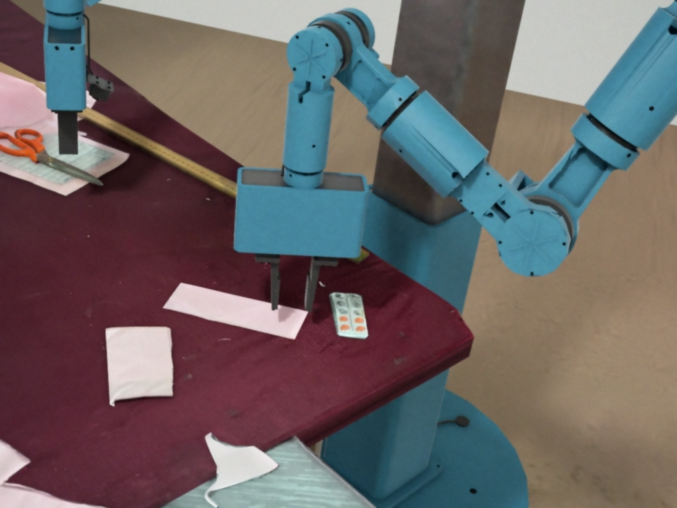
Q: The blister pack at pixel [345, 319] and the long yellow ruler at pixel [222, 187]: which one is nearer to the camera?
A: blister pack
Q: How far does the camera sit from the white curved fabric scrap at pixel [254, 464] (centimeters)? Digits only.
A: 97.2
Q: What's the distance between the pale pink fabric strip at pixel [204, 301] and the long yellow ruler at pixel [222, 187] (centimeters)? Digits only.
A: 27.8
